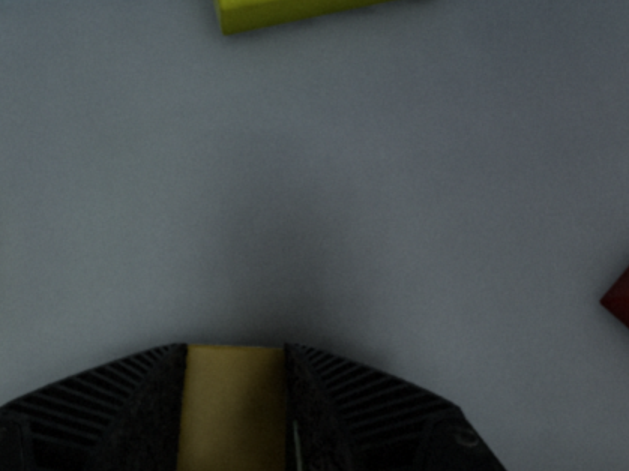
depth to the surface at (x=20, y=42) - 5.8 inches
estimated 3D distance, the pale yellow short block @ (x=246, y=386) to the surface at (x=18, y=423) - 2.3 inches
the surface at (x=602, y=414)-the surface at (x=213, y=374) closer to camera - The surface at (x=213, y=374)
farther one between the surface at (x=273, y=362) and the surface at (x=137, y=137) - The surface at (x=137, y=137)
camera-nearest of the surface at (x=18, y=423) and the pale yellow short block @ (x=246, y=386) - The surface at (x=18, y=423)
depth reading for the surface at (x=102, y=458) - 2.5 inches
Euclidean distance the surface at (x=213, y=374) to the surface at (x=102, y=458) - 2.0 inches
Euclidean the surface at (x=602, y=414)–the surface at (x=273, y=362) - 4.2 inches
